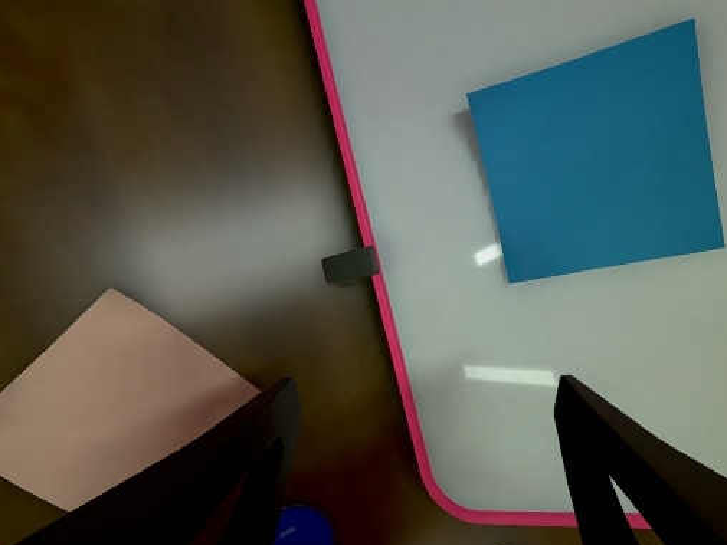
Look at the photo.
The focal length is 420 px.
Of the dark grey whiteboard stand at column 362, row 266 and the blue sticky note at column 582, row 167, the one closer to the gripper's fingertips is the dark grey whiteboard stand.
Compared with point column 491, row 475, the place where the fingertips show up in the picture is higher.
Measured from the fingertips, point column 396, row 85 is 13 cm away.
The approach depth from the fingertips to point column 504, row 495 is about 4 cm.
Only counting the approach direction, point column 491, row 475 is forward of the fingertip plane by 4 cm.
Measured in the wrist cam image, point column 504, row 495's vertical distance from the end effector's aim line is 10 cm down.
